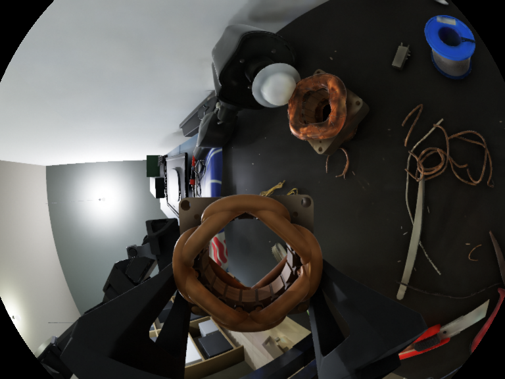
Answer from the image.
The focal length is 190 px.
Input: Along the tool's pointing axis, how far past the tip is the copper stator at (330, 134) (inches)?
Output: around 3.6 in
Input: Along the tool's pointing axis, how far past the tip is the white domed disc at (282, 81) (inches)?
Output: around 5.3 in
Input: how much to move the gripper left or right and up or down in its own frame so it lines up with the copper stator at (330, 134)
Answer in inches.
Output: 3.1 in to the right and 2.3 in up
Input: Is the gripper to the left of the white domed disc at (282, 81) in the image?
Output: yes
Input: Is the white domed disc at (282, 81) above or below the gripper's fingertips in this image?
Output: above
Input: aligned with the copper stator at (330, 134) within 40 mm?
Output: no
